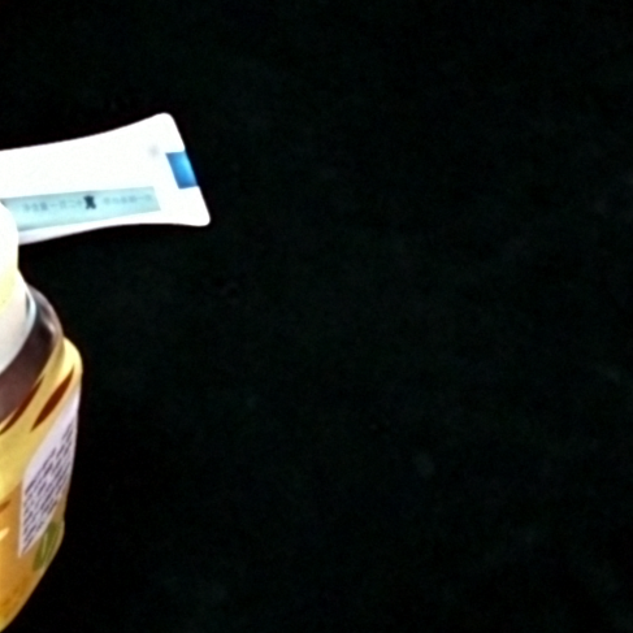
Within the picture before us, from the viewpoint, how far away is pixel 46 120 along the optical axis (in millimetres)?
632

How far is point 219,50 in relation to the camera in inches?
26.25

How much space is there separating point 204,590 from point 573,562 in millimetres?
137

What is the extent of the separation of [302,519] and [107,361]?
0.094 meters

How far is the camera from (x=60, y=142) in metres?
0.627

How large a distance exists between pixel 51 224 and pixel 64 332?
0.138 feet

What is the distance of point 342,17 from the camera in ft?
2.259

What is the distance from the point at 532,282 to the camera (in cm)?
63.4

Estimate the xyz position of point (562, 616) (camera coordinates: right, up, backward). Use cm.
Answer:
(8.8, -10.8, -56.1)

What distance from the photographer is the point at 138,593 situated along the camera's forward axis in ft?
1.756

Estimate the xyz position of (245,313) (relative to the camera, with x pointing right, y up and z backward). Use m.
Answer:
(-0.028, 0.001, -0.602)

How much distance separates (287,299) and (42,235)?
99 mm

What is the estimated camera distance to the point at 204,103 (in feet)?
2.135

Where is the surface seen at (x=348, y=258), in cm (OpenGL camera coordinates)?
(1.3, 2.3, -62.4)

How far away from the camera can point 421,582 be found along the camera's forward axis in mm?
557

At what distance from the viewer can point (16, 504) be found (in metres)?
0.436

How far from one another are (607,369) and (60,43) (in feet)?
0.863
